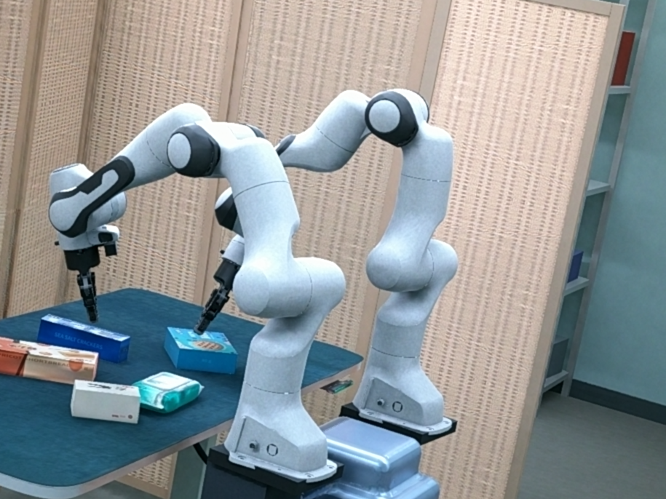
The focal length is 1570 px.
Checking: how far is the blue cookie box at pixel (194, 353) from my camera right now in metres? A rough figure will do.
about 3.6 m
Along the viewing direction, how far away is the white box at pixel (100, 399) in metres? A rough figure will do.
about 3.1 m
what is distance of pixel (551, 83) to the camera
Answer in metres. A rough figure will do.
about 4.1 m
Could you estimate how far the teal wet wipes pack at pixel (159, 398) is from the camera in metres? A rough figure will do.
about 3.2 m
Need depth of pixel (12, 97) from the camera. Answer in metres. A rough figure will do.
about 4.1 m
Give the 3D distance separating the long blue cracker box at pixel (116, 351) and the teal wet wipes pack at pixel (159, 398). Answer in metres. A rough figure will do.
about 0.3 m
